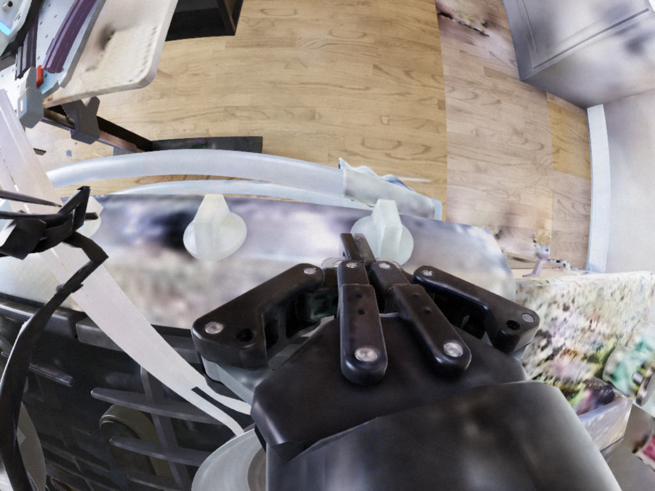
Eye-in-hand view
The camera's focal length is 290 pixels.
The horizontal and vertical correction to target the stove knob at pixel (208,227) is 3.5 inches to the left and 0.4 inches up.
The horizontal and vertical correction to target the oven door handle at pixel (249,167) is 3.1 inches to the left and 1.1 inches up.
The horizontal and vertical correction to target the surface at (127,18) is 10.4 inches to the left and 9.8 inches up.
